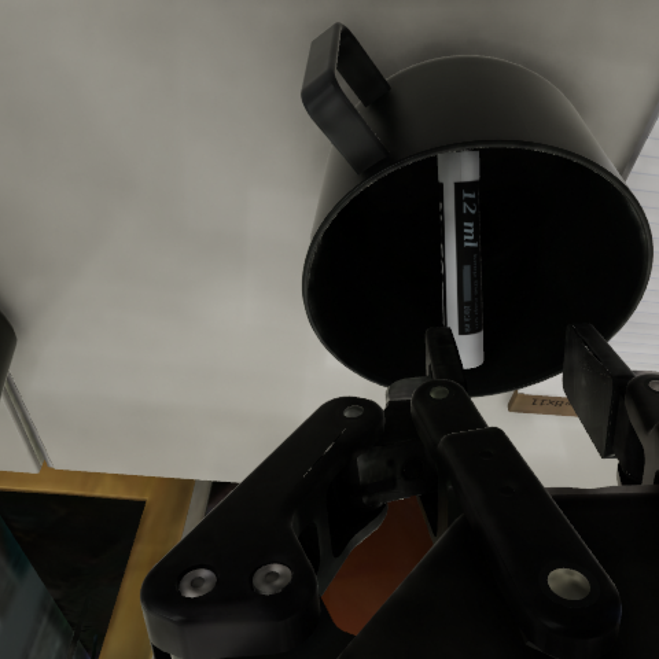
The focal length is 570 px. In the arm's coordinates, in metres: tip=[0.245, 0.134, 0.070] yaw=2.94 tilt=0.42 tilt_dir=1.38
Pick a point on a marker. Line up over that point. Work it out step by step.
Marker: at (452, 183)
Spot straight below the gripper: (471, 189)
Offset right in the picture ≈ -0.009 m
Offset up in the picture ≈ 0.002 m
Picture right, in the arm's axes = (cos(yaw), sin(yaw)) = (cos(2.94), sin(2.94)) = (-0.980, 0.200)
Picture up, in the arm's axes = (-sin(yaw), cos(yaw)) = (-0.200, -0.980)
Move = offset right × picture right + offset up × picture up = -0.009 × (-0.980, 0.200) + 0.002 × (-0.200, -0.980) = (0.008, -0.004) m
Target = tip + move = (0.245, 0.134) + (0.008, -0.004) = (0.253, 0.130) m
Distance to move = √(0.008² + (-0.004)²) = 0.009 m
Already lined up (within 0.02 m)? 0.009 < 0.02, so yes
